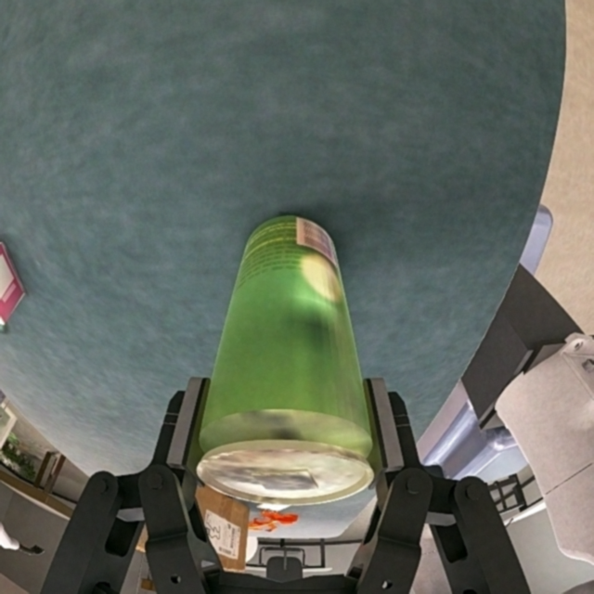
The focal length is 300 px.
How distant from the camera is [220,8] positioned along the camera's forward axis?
10.5 centimetres

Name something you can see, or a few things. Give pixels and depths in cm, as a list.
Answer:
- green drink can (287, 389): 8.0 cm

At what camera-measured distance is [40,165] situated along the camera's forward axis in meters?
0.148

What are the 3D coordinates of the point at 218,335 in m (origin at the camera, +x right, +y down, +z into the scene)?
(-0.064, 0.032, 0.240)

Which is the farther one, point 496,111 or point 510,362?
point 510,362

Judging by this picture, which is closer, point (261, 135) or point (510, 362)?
point (261, 135)

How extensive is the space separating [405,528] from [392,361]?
0.680 feet

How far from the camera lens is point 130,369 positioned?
0.890 feet

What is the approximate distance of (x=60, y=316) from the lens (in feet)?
0.757

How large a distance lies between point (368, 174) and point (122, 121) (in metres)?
0.154

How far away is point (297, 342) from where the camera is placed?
0.094 meters

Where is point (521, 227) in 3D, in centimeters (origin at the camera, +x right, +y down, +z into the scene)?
(16.8, -5.2, 17.9)

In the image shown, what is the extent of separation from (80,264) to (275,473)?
8.67 inches

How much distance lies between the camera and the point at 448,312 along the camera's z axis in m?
0.225

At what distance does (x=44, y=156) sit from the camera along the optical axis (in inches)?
5.70

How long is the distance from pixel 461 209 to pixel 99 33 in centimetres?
25.9

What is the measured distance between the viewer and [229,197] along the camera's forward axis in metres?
0.173

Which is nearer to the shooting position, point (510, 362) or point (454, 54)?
point (454, 54)
